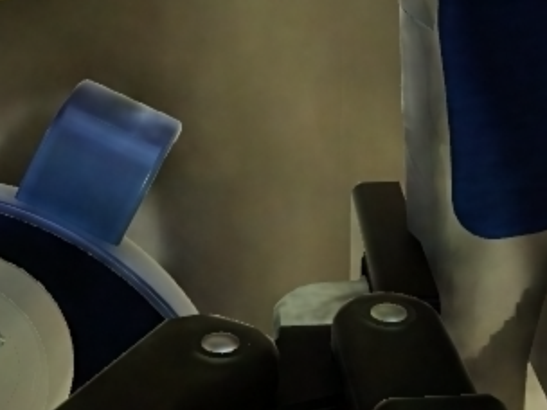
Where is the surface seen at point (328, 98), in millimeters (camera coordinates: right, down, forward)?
(10, -20, 225)

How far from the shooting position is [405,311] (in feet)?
0.414

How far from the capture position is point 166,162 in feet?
0.740

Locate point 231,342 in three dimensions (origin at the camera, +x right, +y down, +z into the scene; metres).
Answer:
(-0.004, 0.014, 0.120)

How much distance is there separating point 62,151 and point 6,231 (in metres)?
0.049

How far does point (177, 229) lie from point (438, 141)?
0.323ft

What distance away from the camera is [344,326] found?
0.124 meters

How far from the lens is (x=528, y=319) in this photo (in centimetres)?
15.1

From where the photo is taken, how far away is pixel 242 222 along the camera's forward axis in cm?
22.7

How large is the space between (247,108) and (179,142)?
0.015m

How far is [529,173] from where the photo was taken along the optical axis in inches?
5.54

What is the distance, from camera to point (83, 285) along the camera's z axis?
225 mm

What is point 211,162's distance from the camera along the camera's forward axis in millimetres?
226

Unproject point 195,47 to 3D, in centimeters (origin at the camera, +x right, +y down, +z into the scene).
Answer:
(-1.5, -3.0, 22.3)

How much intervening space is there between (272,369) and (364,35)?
11.7 centimetres

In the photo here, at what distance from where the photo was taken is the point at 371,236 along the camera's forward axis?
0.150 meters
